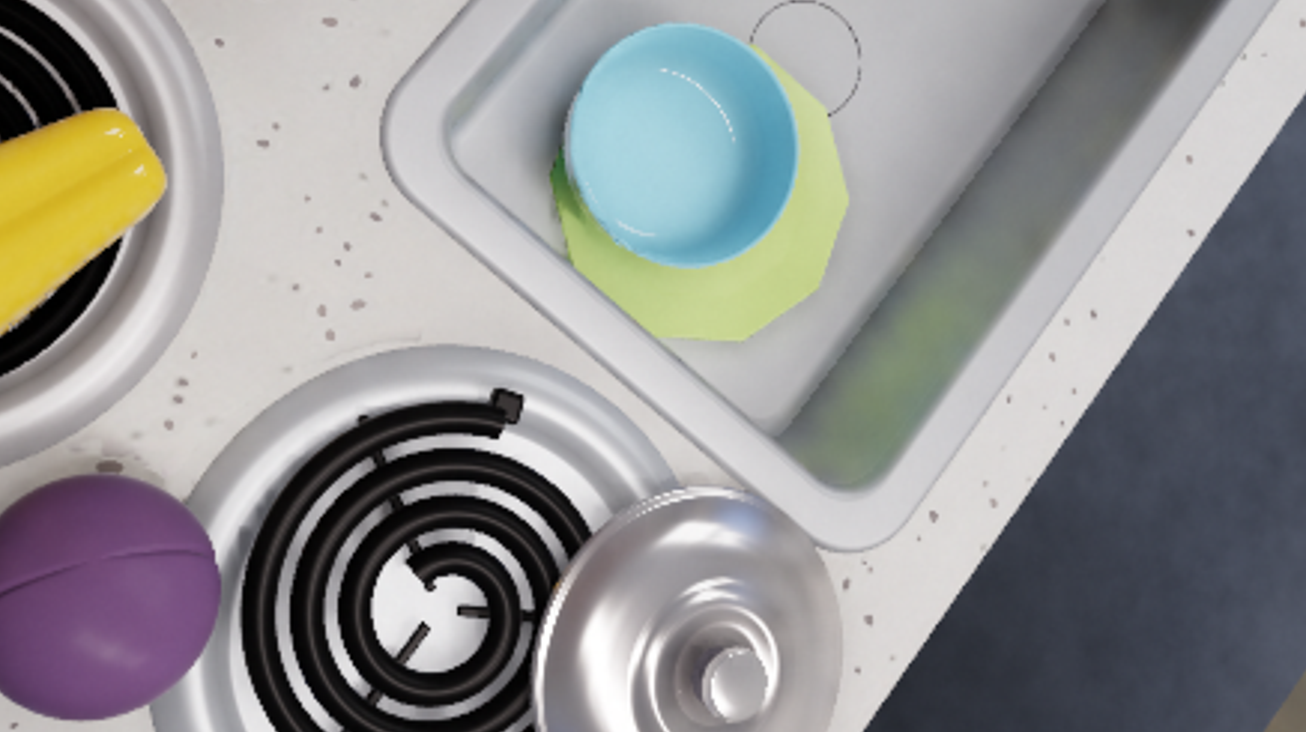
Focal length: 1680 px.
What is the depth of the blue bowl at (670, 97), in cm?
52.7
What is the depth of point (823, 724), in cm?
47.5
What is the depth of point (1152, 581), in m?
1.086
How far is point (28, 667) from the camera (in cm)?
37.7
